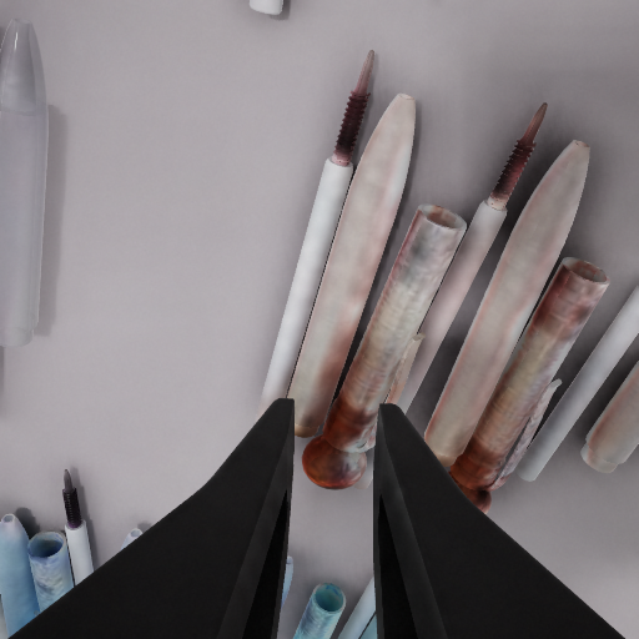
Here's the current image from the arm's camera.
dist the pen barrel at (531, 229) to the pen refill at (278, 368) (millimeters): 66
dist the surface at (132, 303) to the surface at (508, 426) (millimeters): 96
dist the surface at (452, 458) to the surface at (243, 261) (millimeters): 73
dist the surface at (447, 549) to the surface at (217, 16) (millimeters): 105
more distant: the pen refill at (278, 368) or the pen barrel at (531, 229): pen refill
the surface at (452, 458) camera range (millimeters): 175
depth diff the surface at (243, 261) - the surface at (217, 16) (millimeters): 29
